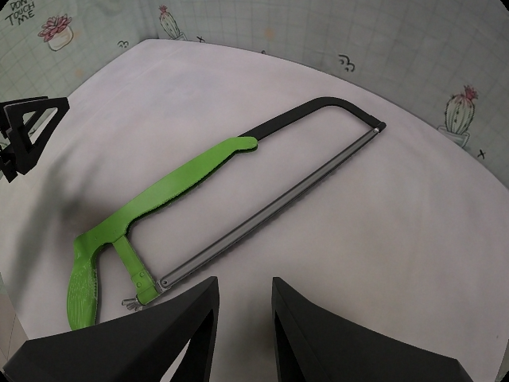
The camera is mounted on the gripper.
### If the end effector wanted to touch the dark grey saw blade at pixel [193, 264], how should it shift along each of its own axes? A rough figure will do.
0.05 metres left, 0.04 metres down, 0.08 metres forward

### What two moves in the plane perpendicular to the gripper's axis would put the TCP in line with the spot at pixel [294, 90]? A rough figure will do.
0.06 metres right, 0.14 metres up

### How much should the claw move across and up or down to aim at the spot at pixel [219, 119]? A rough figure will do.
0.04 metres left, 0.09 metres up

